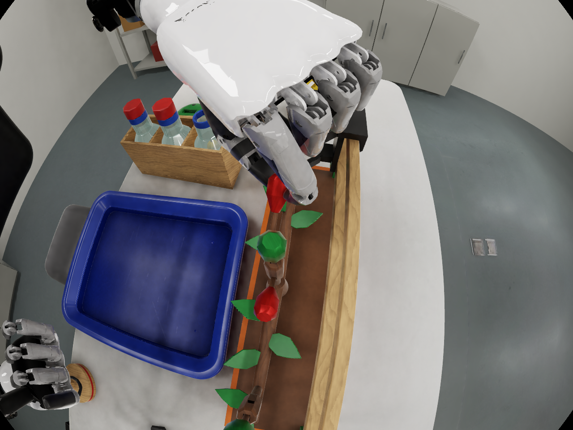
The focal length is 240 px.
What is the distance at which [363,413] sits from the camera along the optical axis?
0.215 meters

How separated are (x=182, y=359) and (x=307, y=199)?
247mm

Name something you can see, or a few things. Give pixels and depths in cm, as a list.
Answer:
- red teardrop-shaped bulb (269,307): 13.8 cm
- blue container (165,261): 29.8 cm
- red bottle stopper (137,106): 25.9 cm
- green fruit (271,243): 11.9 cm

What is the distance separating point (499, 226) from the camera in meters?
1.135

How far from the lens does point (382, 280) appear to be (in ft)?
0.968

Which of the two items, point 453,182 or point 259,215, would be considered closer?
point 259,215

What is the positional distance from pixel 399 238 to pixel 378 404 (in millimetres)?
235

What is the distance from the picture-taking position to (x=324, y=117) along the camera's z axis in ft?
0.301

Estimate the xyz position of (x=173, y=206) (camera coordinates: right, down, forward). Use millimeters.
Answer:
(-160, -12, 312)

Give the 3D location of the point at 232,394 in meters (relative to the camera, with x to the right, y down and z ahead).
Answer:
(-0.048, 0.161, 0.168)

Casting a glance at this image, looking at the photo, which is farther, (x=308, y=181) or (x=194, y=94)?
(x=194, y=94)

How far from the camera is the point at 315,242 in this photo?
27.1 centimetres

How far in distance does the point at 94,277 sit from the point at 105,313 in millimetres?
63

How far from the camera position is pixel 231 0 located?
0.083m

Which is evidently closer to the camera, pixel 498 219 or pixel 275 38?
pixel 275 38

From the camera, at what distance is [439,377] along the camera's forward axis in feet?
0.749

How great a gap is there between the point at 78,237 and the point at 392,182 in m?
0.593

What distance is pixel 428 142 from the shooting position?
1.421 meters
